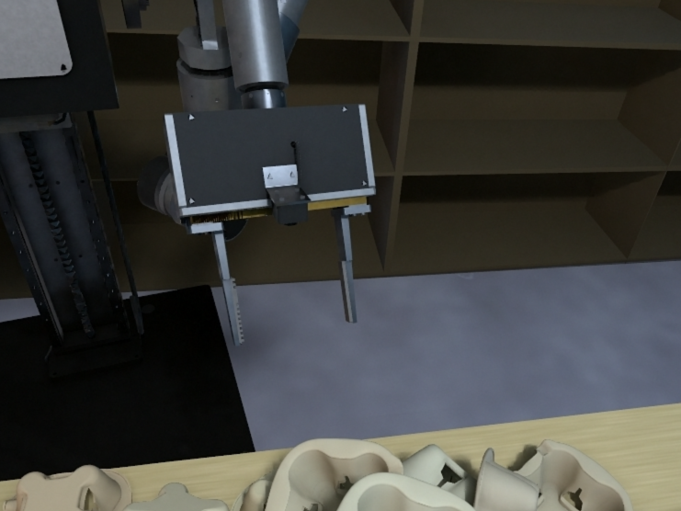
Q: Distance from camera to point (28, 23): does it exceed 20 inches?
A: Yes
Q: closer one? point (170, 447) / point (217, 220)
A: Point (217, 220)
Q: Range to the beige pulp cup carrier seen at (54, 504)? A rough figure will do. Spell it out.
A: Twenty inches
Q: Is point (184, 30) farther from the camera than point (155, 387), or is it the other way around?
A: Point (155, 387)
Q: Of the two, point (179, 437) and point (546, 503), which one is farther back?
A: Point (179, 437)
